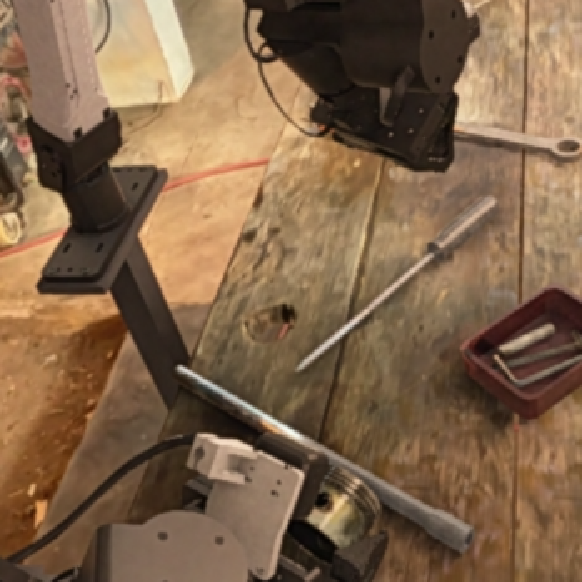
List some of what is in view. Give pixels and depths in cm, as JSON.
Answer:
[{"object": "combination wrench", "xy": [491, 134], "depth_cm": 88.0}, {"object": "long steel bar", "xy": [427, 516], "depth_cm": 54.0}, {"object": "thin steel screwdriver", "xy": [486, 212], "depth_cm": 76.5}]

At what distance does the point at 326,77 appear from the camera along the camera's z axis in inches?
20.90

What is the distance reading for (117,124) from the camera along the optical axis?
816 mm

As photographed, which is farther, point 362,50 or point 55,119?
point 55,119

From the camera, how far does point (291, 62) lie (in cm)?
52.1

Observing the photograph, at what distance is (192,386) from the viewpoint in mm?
684

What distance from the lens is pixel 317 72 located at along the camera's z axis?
0.526 meters

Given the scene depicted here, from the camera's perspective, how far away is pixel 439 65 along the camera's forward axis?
0.475 meters

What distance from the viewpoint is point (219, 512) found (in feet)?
1.510

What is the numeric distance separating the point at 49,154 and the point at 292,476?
0.490m

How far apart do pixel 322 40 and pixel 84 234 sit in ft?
1.558

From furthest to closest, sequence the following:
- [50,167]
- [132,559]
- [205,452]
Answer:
[50,167] → [205,452] → [132,559]

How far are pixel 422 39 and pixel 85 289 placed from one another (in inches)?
19.76

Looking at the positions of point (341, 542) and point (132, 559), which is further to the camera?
point (341, 542)

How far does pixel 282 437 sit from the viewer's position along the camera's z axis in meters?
0.464

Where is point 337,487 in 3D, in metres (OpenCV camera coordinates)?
(0.032, 0.133, 0.529)

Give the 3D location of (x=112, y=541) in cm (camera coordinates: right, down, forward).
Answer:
(-8.1, 11.4, 35.8)

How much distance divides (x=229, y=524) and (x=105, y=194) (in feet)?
1.637
